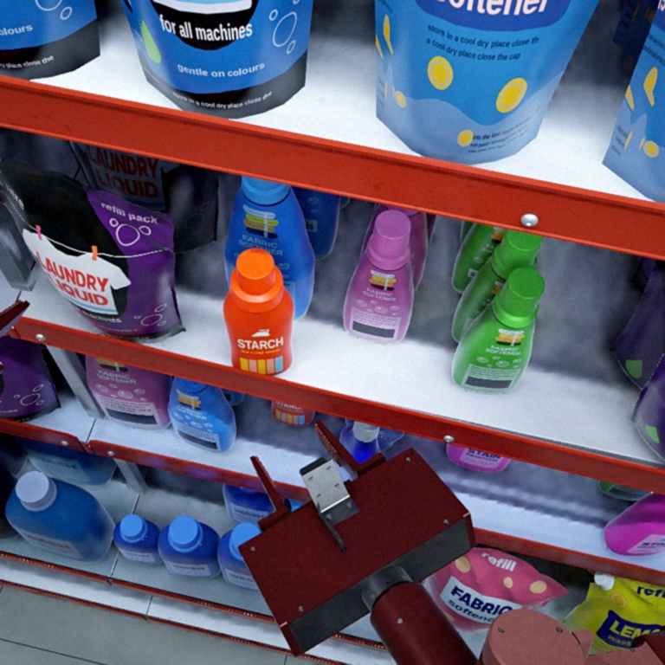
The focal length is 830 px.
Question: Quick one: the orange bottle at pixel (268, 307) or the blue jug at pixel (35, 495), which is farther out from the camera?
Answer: blue jug

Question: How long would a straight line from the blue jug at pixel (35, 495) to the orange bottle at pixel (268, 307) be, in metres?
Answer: 0.631

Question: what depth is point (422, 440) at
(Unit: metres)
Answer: 1.093

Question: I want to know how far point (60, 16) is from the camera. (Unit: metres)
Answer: 0.468

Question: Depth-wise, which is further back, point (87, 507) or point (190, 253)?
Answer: point (87, 507)

